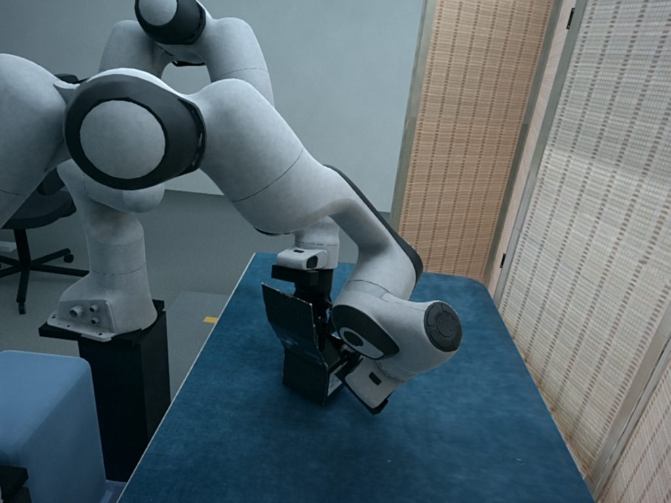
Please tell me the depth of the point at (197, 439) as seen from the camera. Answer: 77.5cm
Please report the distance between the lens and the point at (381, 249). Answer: 68.1cm
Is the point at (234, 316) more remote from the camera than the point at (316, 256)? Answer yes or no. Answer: yes
